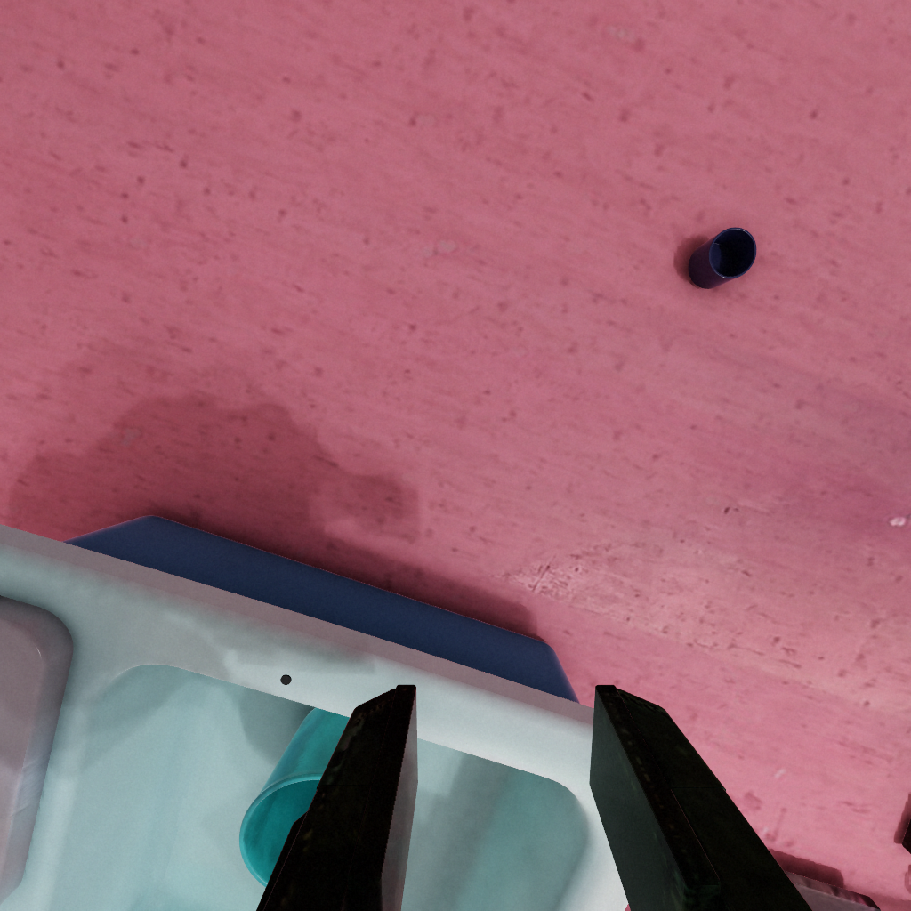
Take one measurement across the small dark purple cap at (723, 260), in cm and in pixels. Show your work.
Real span ~ 2.2 cm
Edges: (709, 239), (735, 278)
Span in the image = sqrt((735 - 709)**2 + (278 - 239)**2) = 47 px
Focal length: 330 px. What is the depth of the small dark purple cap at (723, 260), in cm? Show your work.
Distance = focal length * real span / span in the image = 330 * 2.2 / 47 = 15.4 cm
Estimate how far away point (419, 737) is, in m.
0.111
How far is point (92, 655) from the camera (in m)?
0.105
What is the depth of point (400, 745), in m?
0.062
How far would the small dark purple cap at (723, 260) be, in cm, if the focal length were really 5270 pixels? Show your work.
Distance = focal length * real span / span in the image = 5270 * 2.2 / 47 = 246.7 cm
